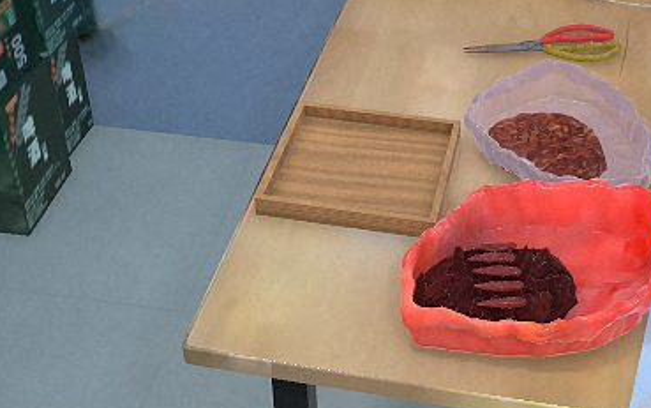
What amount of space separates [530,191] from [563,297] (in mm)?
151

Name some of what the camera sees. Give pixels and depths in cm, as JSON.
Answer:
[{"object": "wooden tray", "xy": [351, 115], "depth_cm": 134.6}]

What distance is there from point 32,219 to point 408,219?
1380 mm

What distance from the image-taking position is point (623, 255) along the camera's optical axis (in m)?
1.153

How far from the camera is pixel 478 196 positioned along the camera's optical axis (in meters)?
1.163

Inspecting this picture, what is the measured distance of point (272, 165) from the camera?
1.259 meters

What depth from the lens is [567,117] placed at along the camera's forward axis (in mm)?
1329

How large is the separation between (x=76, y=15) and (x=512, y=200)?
1519 millimetres

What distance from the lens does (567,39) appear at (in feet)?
4.917

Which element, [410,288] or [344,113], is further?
[344,113]

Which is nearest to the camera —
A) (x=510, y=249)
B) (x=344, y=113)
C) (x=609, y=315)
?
(x=609, y=315)

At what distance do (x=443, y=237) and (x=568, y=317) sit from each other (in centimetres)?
15.5

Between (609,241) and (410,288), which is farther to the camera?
(609,241)

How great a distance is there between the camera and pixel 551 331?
100.6 centimetres

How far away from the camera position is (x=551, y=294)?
42.60 inches

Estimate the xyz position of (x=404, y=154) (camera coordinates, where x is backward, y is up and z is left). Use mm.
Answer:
(-1297, 61, -98)

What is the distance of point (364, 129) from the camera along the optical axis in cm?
133.8

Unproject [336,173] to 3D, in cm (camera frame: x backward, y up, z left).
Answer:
(-127.0, 3.6, -1.3)
